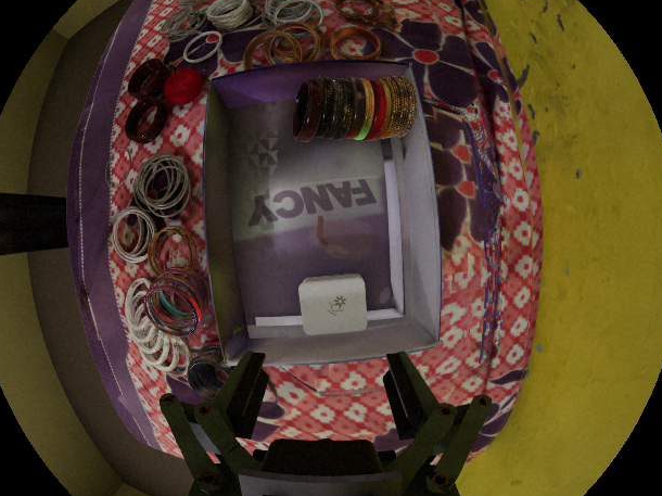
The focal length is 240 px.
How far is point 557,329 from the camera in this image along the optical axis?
8.36 inches

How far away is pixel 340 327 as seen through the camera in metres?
0.23

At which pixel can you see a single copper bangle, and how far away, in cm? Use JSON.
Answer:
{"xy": [338, 54], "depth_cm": 23.3}

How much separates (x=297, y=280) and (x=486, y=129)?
312mm

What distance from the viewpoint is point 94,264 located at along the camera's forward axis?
260 mm

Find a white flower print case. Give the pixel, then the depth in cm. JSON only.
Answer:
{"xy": [336, 315], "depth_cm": 23.3}

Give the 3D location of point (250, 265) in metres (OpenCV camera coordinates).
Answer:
(-0.089, 0.019, 0.260)

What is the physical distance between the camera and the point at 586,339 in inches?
6.25

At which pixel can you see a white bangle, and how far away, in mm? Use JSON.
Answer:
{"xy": [130, 292], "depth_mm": 253}

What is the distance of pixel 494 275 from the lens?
0.27 metres

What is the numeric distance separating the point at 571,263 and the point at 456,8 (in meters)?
0.45

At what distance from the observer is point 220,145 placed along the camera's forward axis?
0.23 m

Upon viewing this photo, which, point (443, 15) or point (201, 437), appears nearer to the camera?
point (201, 437)

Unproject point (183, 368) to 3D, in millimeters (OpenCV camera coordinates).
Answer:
(-207, 170, 271)

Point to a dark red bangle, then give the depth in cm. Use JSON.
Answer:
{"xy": [298, 123], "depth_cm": 24.4}

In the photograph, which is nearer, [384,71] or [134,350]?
[384,71]

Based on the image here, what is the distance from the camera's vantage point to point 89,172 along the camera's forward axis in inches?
9.72

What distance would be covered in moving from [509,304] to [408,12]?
459mm

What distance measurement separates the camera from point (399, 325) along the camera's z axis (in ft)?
0.85

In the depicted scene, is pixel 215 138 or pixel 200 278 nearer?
pixel 215 138

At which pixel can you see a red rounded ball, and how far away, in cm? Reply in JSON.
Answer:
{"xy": [186, 80], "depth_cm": 21.0}

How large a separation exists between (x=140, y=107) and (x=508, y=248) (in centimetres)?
54.2
